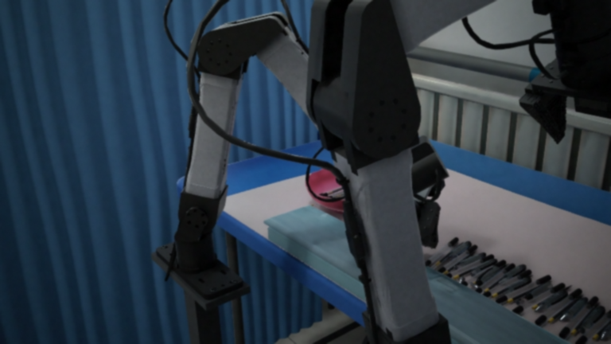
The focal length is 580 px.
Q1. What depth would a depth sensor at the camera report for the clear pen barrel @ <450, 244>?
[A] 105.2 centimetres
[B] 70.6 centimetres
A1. [A] 105.2 centimetres

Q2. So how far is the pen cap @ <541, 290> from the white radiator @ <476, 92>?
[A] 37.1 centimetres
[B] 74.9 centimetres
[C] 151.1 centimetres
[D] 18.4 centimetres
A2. [B] 74.9 centimetres

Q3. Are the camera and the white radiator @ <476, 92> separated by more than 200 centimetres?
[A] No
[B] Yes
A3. [A] No

